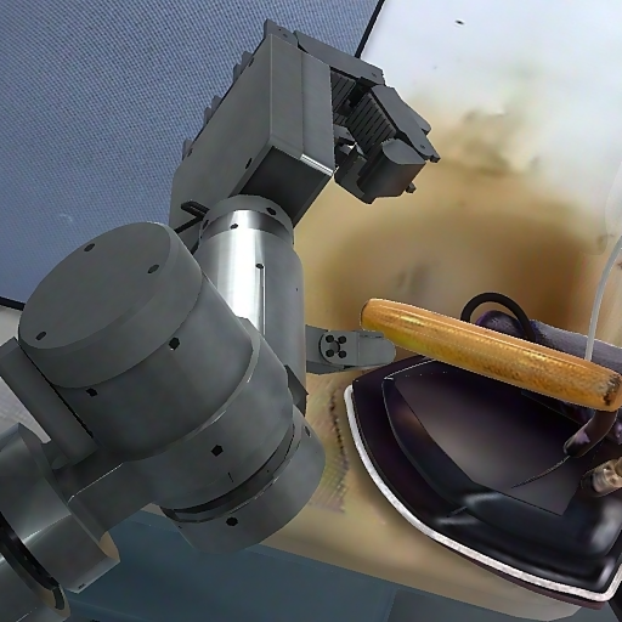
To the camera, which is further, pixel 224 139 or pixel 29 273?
pixel 29 273

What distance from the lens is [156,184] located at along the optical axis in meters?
1.211

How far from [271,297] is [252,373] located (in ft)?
0.335

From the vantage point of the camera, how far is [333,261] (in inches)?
45.70

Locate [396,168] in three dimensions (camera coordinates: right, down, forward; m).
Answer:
(0.041, -0.068, 0.836)

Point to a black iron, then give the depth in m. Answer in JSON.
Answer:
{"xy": [488, 416], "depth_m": 1.031}

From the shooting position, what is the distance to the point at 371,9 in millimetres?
1278

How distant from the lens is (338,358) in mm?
869

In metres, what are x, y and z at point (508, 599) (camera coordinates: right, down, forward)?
(0.116, 0.169, 1.032)

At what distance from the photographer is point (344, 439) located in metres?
1.086

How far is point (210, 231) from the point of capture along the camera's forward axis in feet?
2.494

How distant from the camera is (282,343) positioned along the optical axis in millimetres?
687

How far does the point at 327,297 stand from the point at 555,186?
0.171 m

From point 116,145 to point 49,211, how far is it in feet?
0.228

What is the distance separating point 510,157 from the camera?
1.191 meters

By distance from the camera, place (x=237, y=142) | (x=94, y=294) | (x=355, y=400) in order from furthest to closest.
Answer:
(x=355, y=400) → (x=237, y=142) → (x=94, y=294)

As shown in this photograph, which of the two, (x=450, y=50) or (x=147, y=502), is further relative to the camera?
(x=450, y=50)

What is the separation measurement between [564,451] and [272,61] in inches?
12.60
